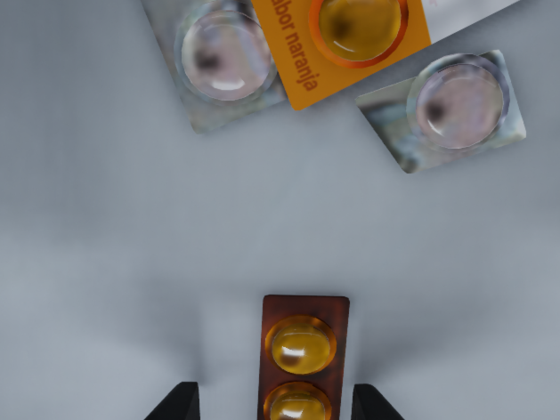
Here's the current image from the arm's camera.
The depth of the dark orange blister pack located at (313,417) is 120 mm.
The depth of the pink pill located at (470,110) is 97 mm.
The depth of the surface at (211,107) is 100 mm.
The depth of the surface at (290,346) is 114 mm.
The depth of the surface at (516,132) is 101 mm.
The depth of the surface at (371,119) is 100 mm.
